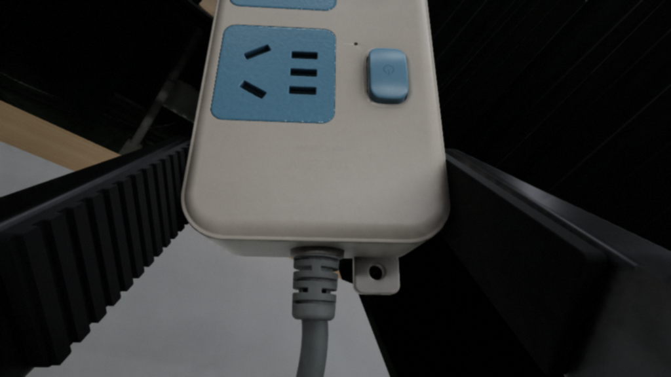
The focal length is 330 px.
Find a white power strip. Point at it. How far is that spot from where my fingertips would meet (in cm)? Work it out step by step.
Where the fingertips would meet: at (318, 168), depth ≈ 11.2 cm
White power strip: at (262, 174), depth ≈ 8.5 cm
Forward = object depth - fingertip depth = 8.5 - 11.2 = -2.7 cm
Right of the fingertips ≈ -1.3 cm
Down from the fingertips ≈ 0.3 cm
Straight-line distance = √(forward² + right² + down²) = √((-2.7)² + (-1.3)² + 0.3²) = 3.0 cm
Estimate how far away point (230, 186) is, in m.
0.084
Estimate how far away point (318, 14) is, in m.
0.106
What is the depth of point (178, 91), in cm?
145.1
